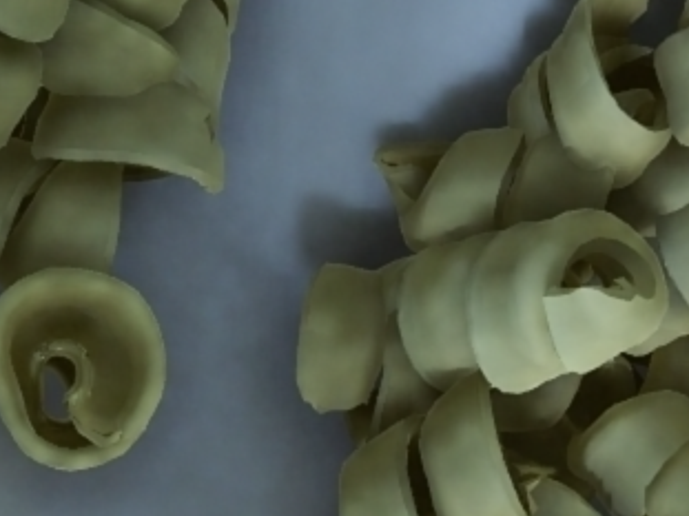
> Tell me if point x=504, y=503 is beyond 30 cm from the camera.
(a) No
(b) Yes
(a)
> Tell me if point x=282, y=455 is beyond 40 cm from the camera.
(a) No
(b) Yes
(a)
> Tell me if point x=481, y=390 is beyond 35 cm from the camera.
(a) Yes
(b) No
(b)
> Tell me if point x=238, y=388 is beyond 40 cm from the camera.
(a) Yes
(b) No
(b)
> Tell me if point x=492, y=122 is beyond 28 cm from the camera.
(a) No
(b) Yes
(a)
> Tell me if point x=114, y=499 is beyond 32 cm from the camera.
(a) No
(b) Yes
(a)
